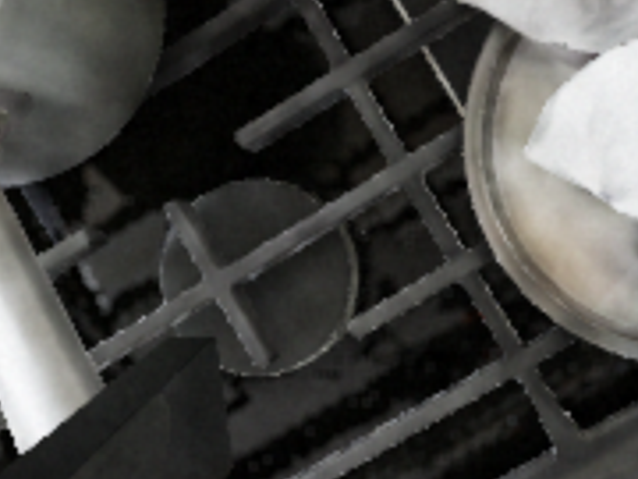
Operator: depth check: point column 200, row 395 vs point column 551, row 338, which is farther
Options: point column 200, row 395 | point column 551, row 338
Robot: point column 551, row 338
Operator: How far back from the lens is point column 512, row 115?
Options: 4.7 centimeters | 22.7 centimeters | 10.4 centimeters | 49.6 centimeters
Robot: 22.7 centimeters
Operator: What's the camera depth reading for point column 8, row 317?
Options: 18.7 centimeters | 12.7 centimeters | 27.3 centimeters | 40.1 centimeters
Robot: 18.7 centimeters
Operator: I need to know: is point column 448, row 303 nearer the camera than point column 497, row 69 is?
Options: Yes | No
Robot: No
